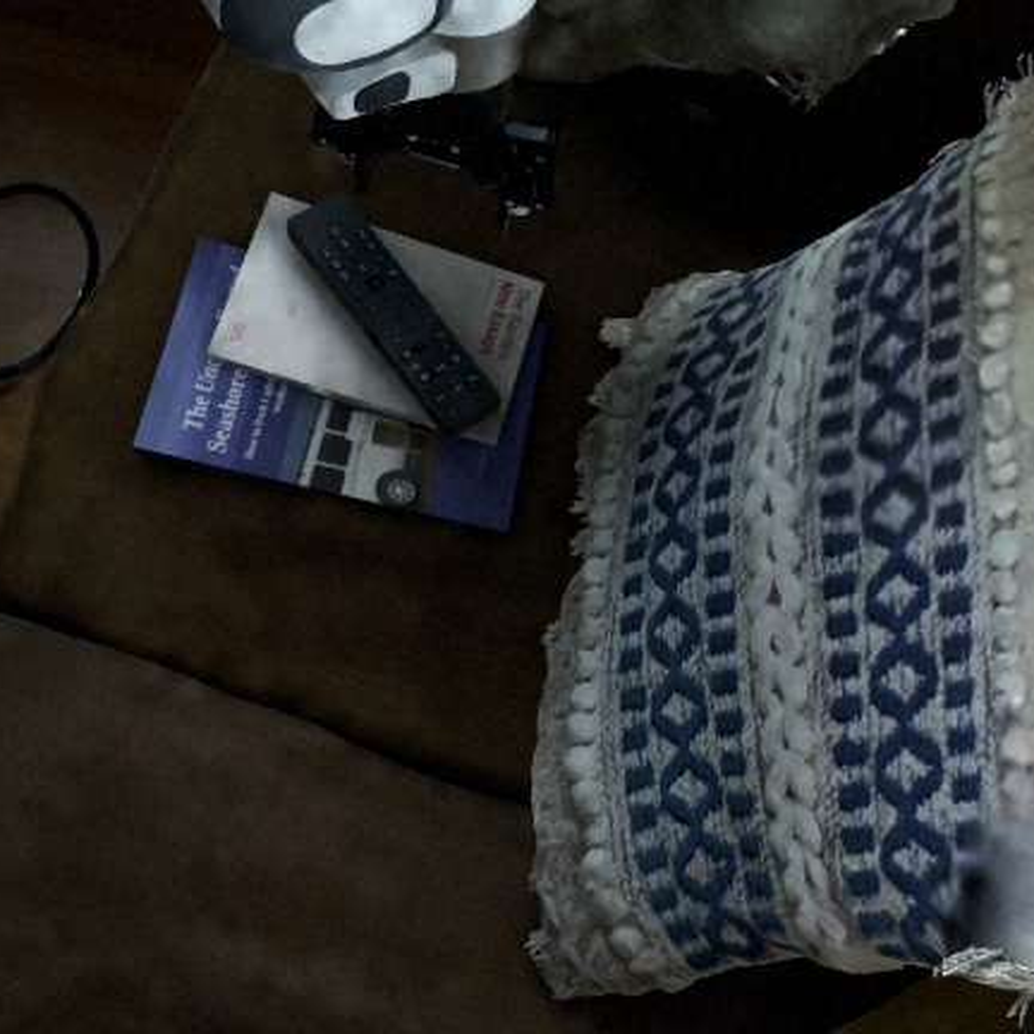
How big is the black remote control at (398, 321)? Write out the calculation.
True size: about 17.6 cm
Opposite edges: (310, 208), (478, 424)
Size in pixels = sqrt((478 - 310)^2 + (424 - 208)^2) = 274 px
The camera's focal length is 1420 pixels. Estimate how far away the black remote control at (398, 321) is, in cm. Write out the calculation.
Depth = focal length * true size / size in pixels = 1420 * 17.6 / 274 = 91.2 cm
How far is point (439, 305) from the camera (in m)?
0.93
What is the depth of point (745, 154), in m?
1.06
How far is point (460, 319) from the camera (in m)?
0.93
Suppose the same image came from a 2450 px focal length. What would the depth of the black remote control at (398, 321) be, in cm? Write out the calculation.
Depth = focal length * true size / size in pixels = 2450 * 17.6 / 274 = 157.4 cm
